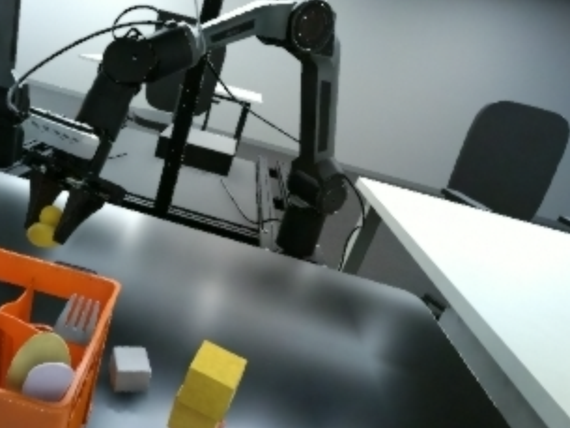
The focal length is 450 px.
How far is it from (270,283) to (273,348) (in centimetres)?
16.6

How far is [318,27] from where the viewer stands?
0.630 m

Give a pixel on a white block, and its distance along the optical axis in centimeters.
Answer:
[129,367], 38.1 centimeters

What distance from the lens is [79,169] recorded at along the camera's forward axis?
18.86 inches

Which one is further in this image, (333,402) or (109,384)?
(333,402)

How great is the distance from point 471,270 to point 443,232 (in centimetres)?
23.0

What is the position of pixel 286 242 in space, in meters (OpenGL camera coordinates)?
(-0.008, -0.051, -0.832)

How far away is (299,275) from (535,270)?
2.125 ft

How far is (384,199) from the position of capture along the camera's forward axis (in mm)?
1401

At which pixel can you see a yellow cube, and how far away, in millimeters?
(219, 372), 311 millimeters

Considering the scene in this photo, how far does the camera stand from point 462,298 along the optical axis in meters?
0.866

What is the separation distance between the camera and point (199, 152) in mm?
1301

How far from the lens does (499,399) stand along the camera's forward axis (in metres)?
0.731

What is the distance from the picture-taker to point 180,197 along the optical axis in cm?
103.9

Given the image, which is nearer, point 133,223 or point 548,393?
point 548,393

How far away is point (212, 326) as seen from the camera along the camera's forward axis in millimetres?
536

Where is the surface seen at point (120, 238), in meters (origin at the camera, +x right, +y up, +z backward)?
(-0.259, -0.039, -0.658)

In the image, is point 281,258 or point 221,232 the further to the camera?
point 221,232

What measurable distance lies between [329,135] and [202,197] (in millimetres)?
434
